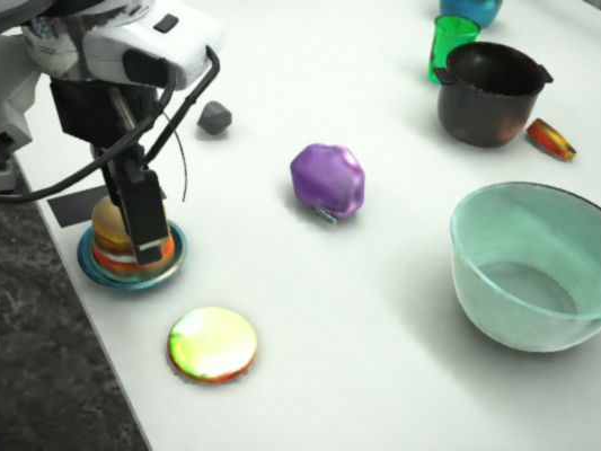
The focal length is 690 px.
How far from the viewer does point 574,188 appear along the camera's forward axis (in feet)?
2.519

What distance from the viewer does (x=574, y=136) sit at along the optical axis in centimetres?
85.2

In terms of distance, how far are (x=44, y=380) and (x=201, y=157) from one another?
2.977 feet

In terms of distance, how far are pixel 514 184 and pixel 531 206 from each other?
31 millimetres

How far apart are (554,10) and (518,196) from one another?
0.666 metres

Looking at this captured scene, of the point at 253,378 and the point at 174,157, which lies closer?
the point at 253,378

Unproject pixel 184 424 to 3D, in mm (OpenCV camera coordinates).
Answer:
(-84, 145, 502)

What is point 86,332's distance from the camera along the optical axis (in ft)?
5.094

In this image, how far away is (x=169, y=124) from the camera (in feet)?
1.312

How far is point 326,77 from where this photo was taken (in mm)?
913

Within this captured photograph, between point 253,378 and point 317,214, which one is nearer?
point 253,378

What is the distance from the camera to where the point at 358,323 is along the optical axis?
590mm

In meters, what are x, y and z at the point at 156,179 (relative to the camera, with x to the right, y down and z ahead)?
(-0.103, -0.032, 0.491)

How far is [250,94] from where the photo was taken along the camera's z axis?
0.863m

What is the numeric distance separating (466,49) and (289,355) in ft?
1.546

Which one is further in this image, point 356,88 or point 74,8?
point 356,88

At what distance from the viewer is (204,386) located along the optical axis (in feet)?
1.735
